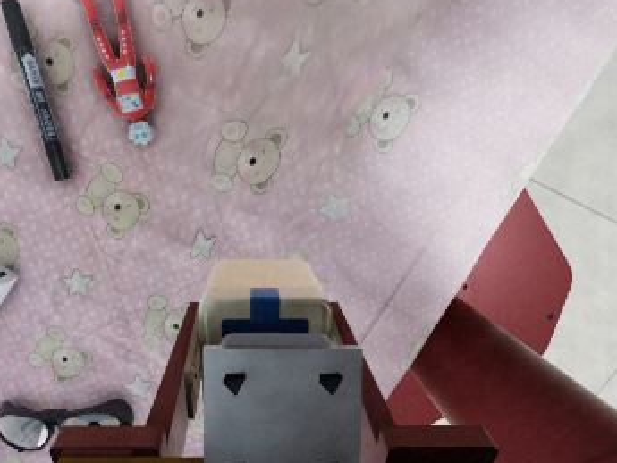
camera depth of the square tin at [233, 270] (cm)	16.0
dist the black marker pen at [49, 131] to the square tin at [233, 270] (cm)	25.4
sensor-to-black glasses at [18, 435] distance (cm)	34.1
far object the black marker pen at [49, 131] vs the surface at [600, 358]	surface at [600, 358]
camera range to the surface at [118, 267] (cm)	34.5
dist the black glasses at [18, 435] to the surface at [381, 29] (cm)	52.2
sensor-to-surface at [143, 167] distance (cm)	33.2
